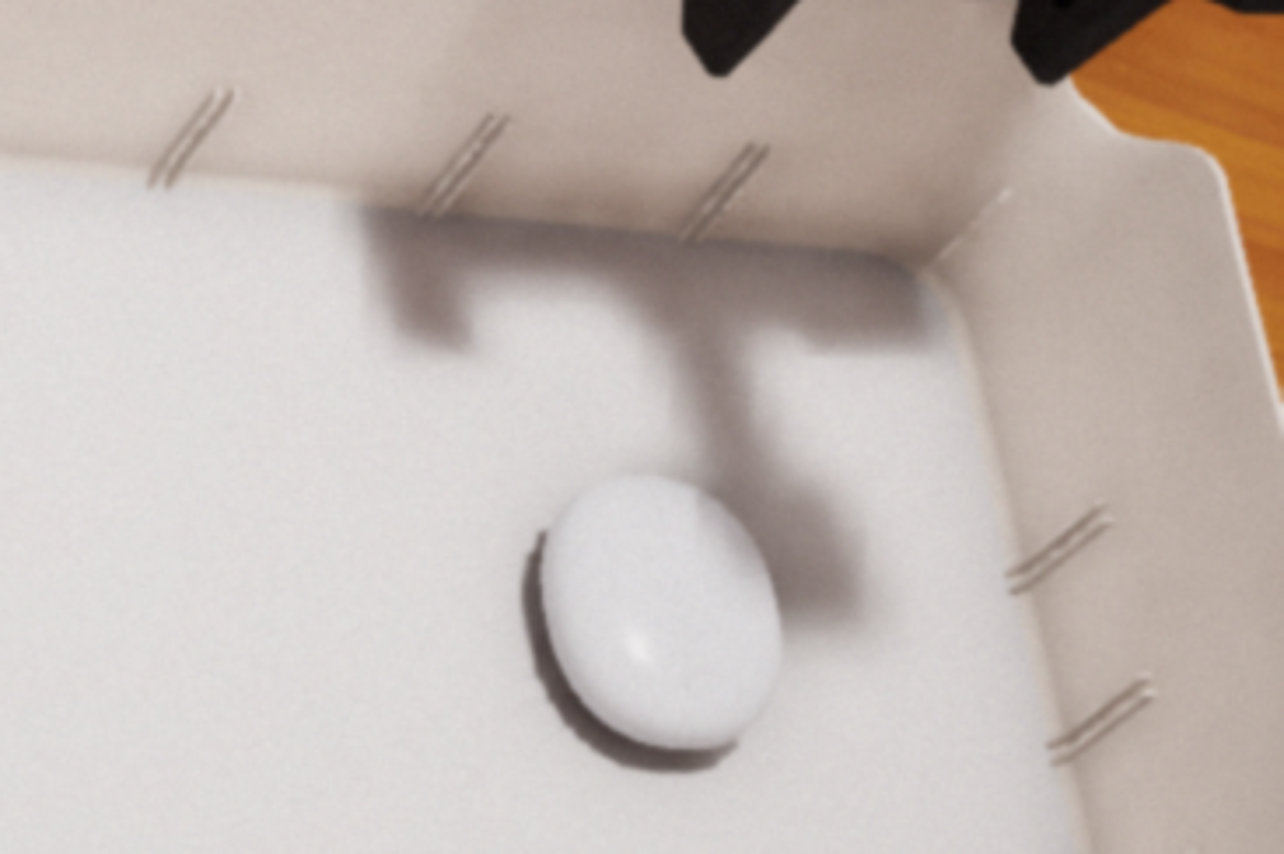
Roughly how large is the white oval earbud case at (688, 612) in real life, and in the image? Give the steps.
Actual span ≈ 4.6 cm
Edges: (546, 612), (776, 612)
Apparent span = 776 - 546 = 230 px
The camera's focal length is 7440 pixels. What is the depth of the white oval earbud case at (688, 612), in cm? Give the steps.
Depth = focal length × actual span / apparent span = 7440 × 4.6 / 230 = 148.8 cm
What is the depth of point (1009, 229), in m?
1.508
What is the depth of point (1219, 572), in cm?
143.8
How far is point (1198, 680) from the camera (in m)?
1.440
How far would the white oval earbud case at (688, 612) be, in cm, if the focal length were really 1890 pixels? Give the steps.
Depth = focal length × actual span / apparent span = 1890 × 4.6 / 230 = 37.8 cm
